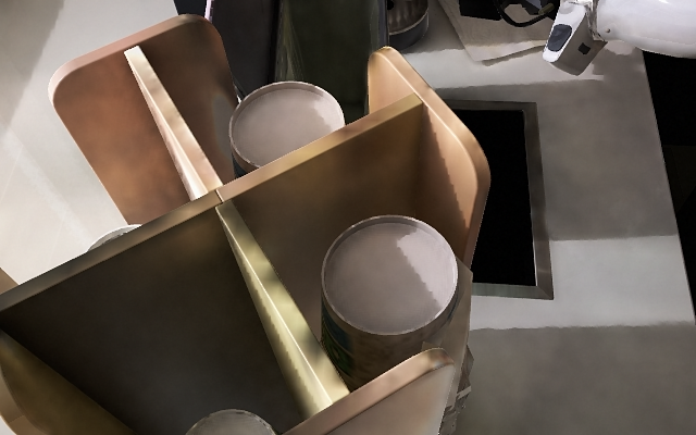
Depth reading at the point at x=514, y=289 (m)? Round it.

~0.75 m

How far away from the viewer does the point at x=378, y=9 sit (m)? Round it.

~0.70 m

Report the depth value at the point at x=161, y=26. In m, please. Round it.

~0.33 m

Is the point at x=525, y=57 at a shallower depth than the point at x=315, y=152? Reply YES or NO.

NO

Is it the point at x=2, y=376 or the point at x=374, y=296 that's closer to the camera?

The point at x=2, y=376

